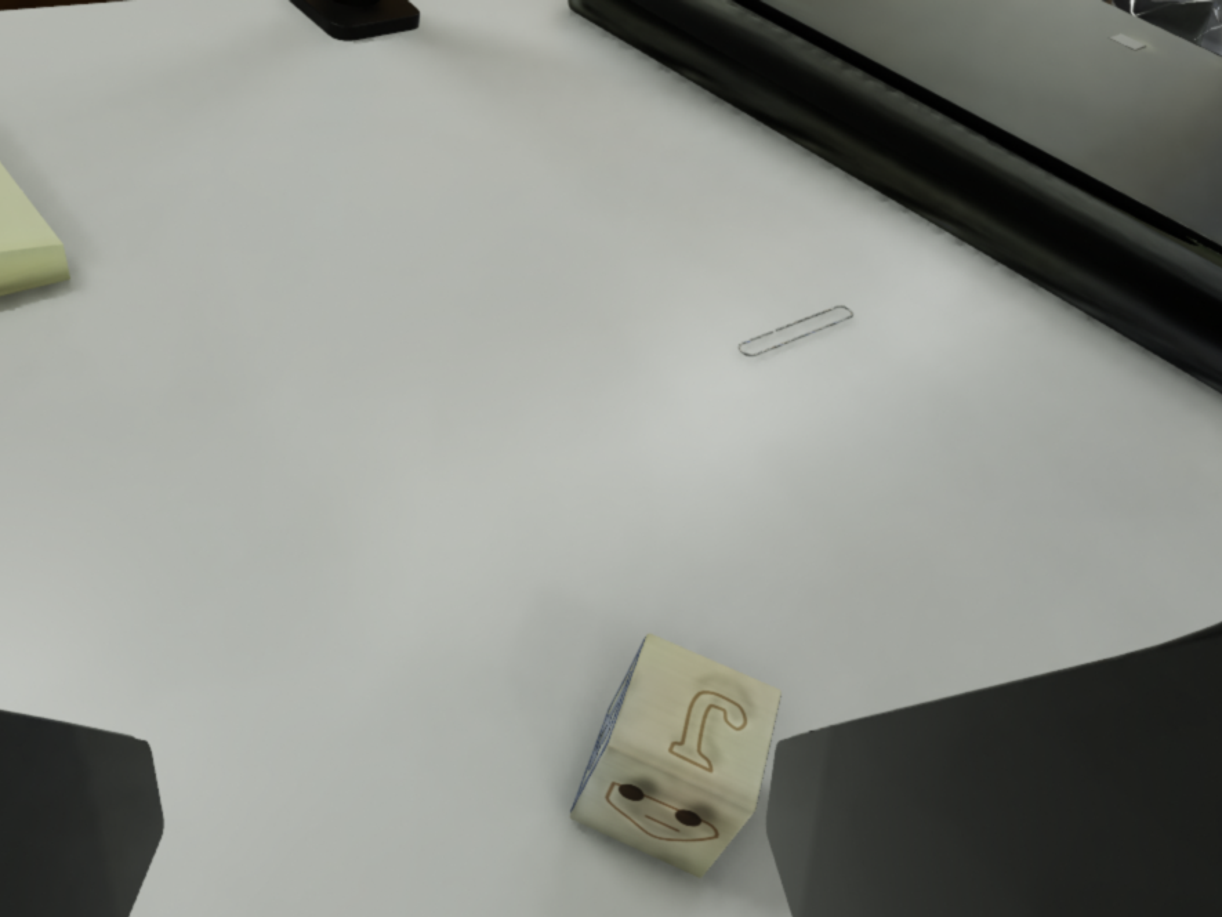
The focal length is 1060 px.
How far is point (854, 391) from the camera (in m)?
0.34
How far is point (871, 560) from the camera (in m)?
0.28
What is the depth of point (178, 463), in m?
0.26
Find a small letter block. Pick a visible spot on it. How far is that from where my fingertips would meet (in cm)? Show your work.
Where the fingertips would meet: pixel (464, 780), depth: about 10.8 cm
Small letter block: pixel (667, 801), depth: about 19.6 cm
Forward = object depth - fingertip depth = 19.6 - 10.8 = 8.8 cm
Right of the fingertips: about 3.4 cm
Down from the fingertips: about 2.8 cm
Total distance = sqrt(forward^2 + right^2 + down^2) = sqrt(8.8^2 + 3.4^2 + 2.8^2) = 9.8 cm
